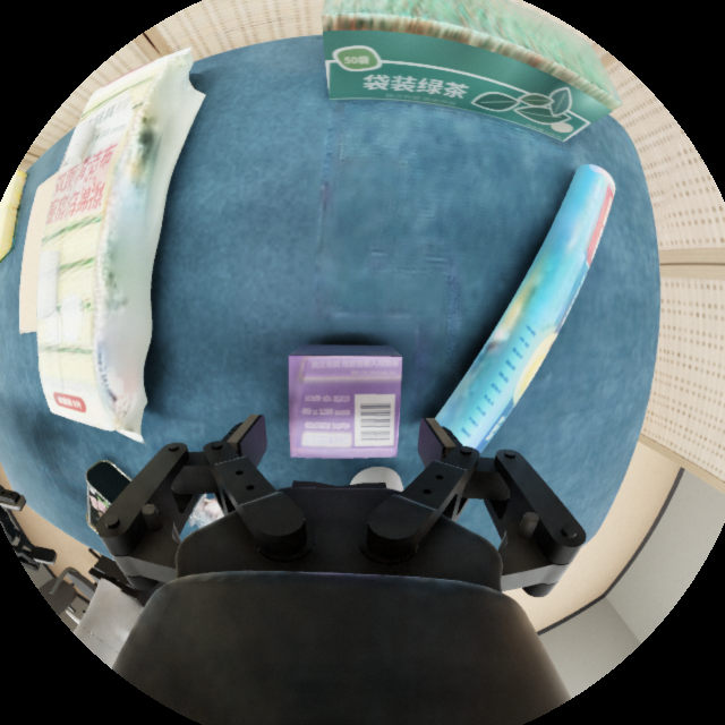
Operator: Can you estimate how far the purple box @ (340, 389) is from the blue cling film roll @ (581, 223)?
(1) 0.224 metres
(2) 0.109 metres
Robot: (1) 0.224 metres
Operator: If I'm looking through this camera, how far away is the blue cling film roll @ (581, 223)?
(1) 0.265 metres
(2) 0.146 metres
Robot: (2) 0.146 metres
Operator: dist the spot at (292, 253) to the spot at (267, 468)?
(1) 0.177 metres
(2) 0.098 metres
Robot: (1) 0.177 metres
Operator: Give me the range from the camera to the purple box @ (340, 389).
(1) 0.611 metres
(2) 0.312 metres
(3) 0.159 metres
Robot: (3) 0.159 metres
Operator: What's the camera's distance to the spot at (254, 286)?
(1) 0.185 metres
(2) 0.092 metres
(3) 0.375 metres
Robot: (1) 0.185 metres
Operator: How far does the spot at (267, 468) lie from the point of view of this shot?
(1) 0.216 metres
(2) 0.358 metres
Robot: (1) 0.216 metres
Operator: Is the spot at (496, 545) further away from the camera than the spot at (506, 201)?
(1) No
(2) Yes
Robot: (2) Yes
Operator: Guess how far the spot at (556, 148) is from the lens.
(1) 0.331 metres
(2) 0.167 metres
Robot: (2) 0.167 metres
